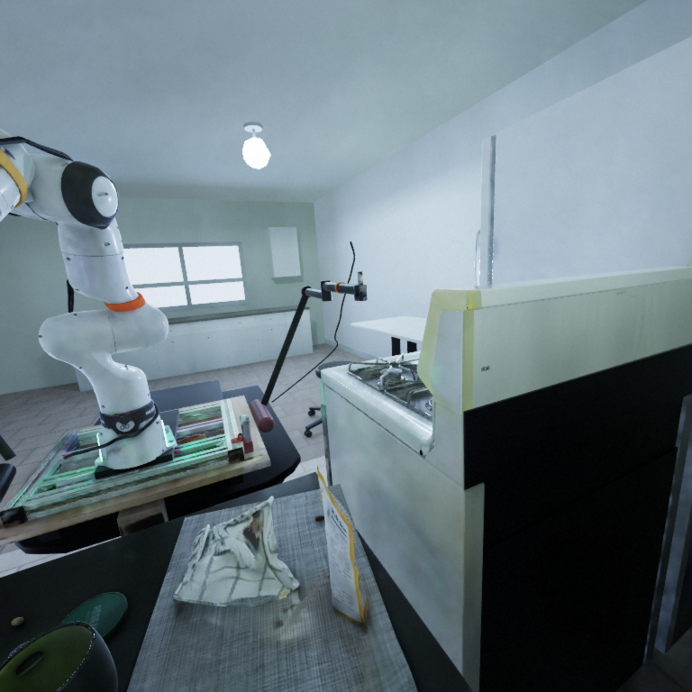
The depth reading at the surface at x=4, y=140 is 46.2 centimetres.
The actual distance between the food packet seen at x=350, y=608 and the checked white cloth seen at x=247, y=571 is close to 16.0 centimetres.
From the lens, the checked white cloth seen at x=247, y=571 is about 49.1 centimetres away.
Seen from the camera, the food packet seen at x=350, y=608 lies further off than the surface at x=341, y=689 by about 7.1 centimetres.
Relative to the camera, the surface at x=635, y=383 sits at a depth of 68.0 centimetres.
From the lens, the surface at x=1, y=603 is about 52.0 centimetres away.
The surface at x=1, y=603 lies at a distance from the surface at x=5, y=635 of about 7.8 centimetres.
